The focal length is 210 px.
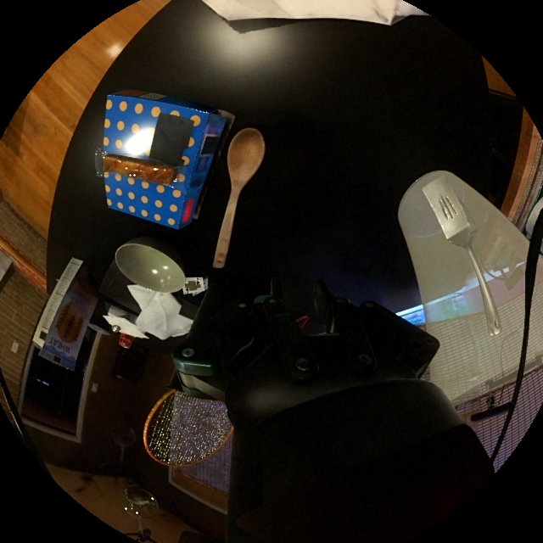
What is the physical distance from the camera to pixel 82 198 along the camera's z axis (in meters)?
0.287

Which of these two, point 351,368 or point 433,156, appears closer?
point 351,368

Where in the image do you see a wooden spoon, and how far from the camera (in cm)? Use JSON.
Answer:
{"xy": [242, 150], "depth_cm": 24.7}

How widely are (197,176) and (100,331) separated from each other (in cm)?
115.3

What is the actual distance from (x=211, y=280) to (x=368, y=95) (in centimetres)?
49.3

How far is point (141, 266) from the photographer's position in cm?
42.7

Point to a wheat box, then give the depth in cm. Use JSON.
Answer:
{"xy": [64, 303], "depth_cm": 37.5}

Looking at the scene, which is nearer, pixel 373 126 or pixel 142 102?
pixel 142 102

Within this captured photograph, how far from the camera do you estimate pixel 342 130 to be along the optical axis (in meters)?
0.220

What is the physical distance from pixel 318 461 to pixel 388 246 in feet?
1.463

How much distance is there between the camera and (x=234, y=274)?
0.483 m

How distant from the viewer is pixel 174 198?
0.267m

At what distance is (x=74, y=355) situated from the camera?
0.416m

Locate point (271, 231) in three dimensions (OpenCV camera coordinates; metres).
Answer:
(-0.001, -0.073, 0.374)

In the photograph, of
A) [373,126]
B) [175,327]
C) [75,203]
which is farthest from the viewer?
[175,327]

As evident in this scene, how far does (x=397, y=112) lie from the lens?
184 mm

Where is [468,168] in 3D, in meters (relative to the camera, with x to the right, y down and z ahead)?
(0.350, -0.183, 0.216)

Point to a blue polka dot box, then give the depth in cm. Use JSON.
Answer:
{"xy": [181, 139], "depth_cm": 19.7}

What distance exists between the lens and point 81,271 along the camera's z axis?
450 millimetres

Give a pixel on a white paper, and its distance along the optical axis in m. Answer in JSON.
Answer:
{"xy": [129, 326], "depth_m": 0.683}

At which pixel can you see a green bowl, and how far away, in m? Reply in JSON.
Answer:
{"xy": [156, 272], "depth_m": 0.448}

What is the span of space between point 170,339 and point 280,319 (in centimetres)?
106.8
